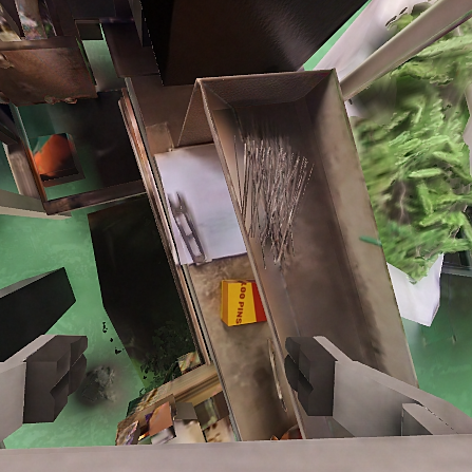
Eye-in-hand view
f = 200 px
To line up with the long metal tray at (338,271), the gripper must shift right.
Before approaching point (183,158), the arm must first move 1.5 cm to the left and 14.3 cm up.
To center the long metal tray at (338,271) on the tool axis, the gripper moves 18.8 cm to the right and 1.2 cm down.
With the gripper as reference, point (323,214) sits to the right.
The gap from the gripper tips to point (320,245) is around 22.9 cm.
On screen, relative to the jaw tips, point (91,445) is lower.
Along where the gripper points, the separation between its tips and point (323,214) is 16.5 cm.
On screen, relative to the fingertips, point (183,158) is higher.
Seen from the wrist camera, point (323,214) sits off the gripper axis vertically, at 6.2 cm up.
